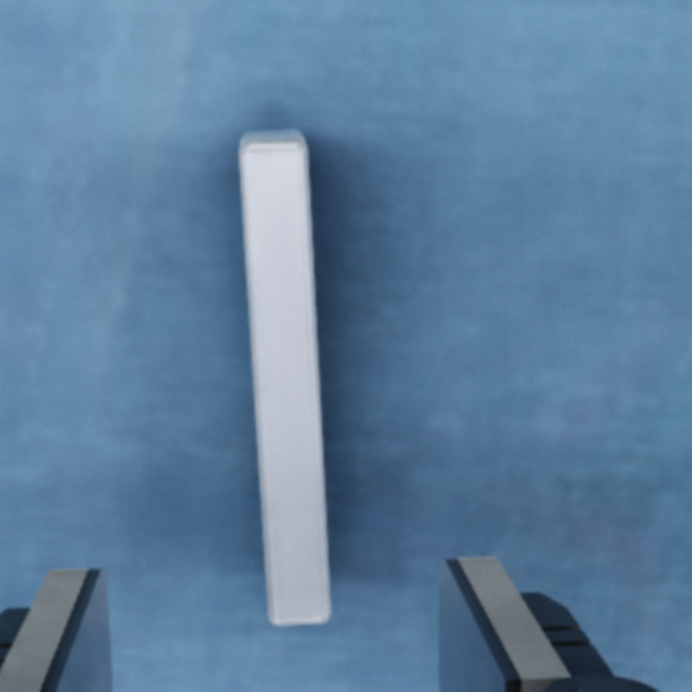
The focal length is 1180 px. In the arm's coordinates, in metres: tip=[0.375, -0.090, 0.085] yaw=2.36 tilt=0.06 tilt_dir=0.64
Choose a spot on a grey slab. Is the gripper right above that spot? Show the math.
Grey slab: pixel (282, 425)
Going straight down, the gripper lands at: (269, 455)
Error right in the picture ≈ 0.002 m
Error up in the picture ≈ 0.006 m
Picture right, in the arm's axes = (cos(yaw), sin(yaw)) = (cos(2.36), sin(2.36)) = (-0.710, 0.704)
Picture up, in the arm's axes = (-sin(yaw), cos(yaw)) = (-0.704, -0.710)
Move = error right × picture right + error up × picture up = 0.002 × (-0.710, 0.704) + 0.006 × (-0.704, -0.710) = (-0.006, -0.003) m
Goal = tip + move = (0.375, -0.090) + (-0.006, -0.003) = (0.369, -0.093) m
Length of the move = √((-0.006)² + (-0.003)²) = 0.007 m
Lined up (within 0.02 m)? 0.007 < 0.02, so yes
